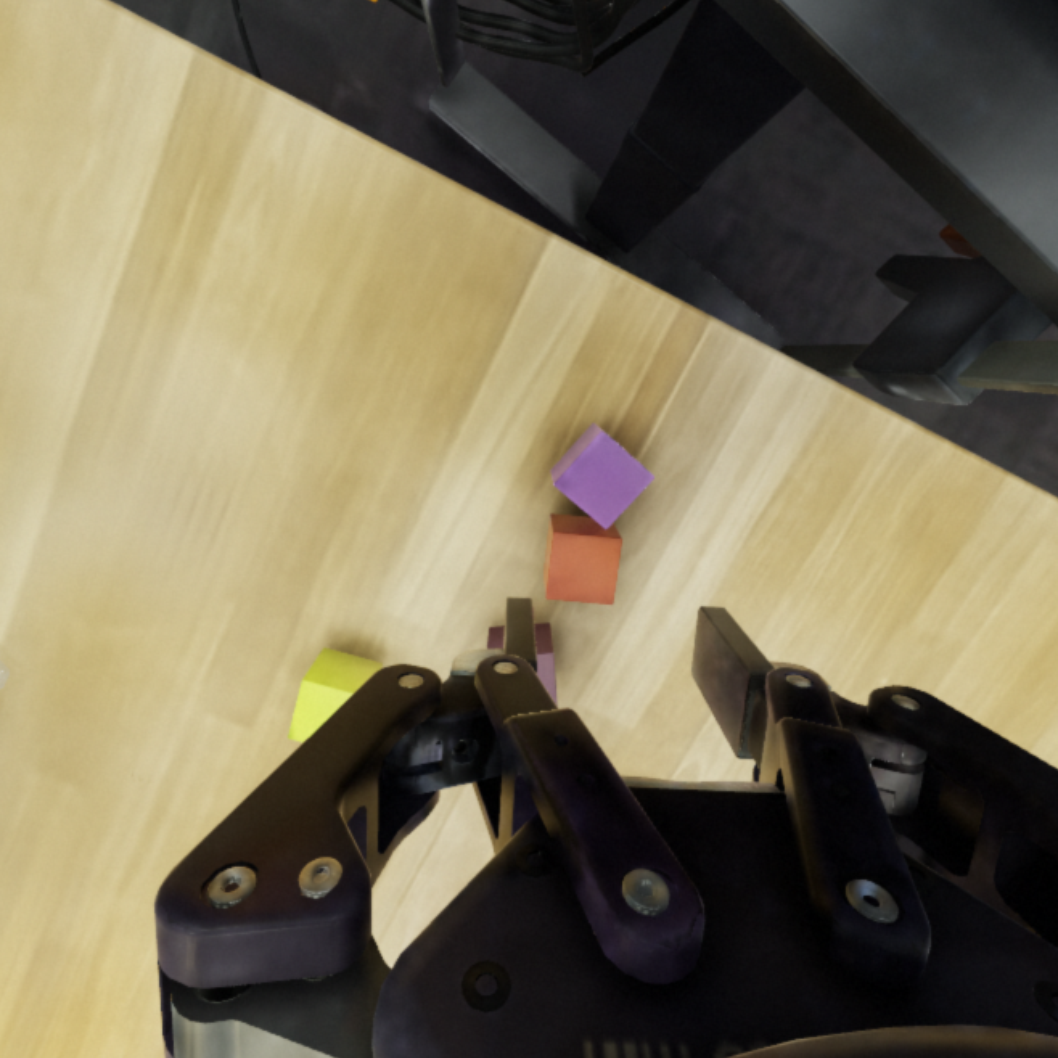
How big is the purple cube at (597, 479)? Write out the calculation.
Actual span ~ 2.6 cm
Endpoints: (575, 504), (625, 448)
Span in the image = sqrt((625 - 575)**2 + (504 - 448)**2) = 75 px
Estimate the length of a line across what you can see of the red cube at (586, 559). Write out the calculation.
Actual span ~ 2.7 cm
Endpoints: (545, 555), (618, 563)
Span in the image = sqrt((618 - 545)**2 + (563 - 555)**2) = 73 px
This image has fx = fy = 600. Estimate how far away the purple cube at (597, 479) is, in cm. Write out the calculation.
Distance = focal length * actual span / span in the image = 600 * 2.6 / 75 = 20.8 cm
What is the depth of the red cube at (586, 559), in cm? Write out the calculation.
Distance = focal length * actual span / span in the image = 600 * 2.7 / 73 = 22.2 cm
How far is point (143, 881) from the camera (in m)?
0.27
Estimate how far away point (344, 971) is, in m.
0.07
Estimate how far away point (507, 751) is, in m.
0.10
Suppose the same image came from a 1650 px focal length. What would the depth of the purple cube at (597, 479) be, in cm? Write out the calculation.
Distance = focal length * actual span / span in the image = 1650 * 2.6 / 75 = 57.2 cm
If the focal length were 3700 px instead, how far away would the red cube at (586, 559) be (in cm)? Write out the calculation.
Distance = focal length * actual span / span in the image = 3700 * 2.7 / 73 = 136.8 cm
